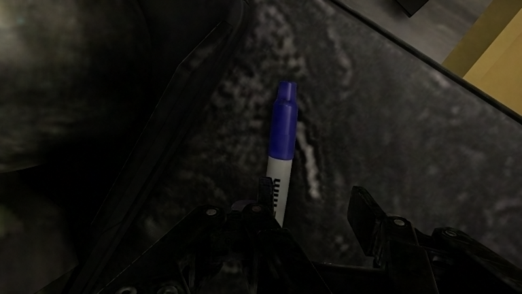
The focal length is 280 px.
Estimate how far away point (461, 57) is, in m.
0.30
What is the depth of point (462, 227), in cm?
21.6
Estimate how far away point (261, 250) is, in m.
0.10
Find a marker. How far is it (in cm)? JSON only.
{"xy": [287, 130], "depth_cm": 21.5}
